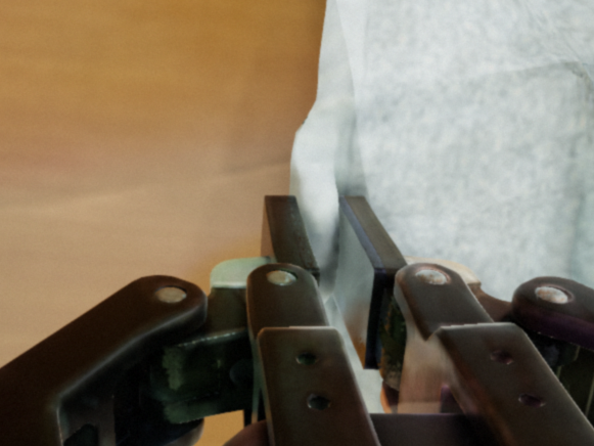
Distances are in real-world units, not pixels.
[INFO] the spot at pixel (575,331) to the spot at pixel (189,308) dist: 2.3 inches
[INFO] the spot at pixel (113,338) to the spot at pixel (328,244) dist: 2.6 inches
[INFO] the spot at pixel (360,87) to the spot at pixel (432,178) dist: 1.0 inches
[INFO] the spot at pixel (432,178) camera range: 6.9 inches
